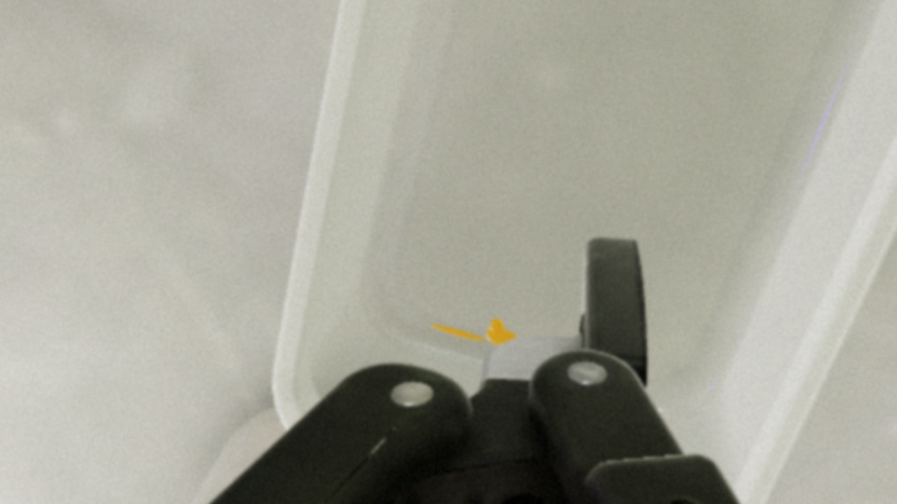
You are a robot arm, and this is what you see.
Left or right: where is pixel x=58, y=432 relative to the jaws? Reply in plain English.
From the hand's current position, pixel x=58, y=432 is to the left.

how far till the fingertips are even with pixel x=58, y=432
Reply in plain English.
Counting only the direction the gripper points, pixel x=58, y=432 is ahead of the jaw tips by 3.7in.

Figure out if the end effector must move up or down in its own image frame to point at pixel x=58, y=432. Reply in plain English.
For the jaws to point directly at pixel x=58, y=432, the camera frame direction is down.

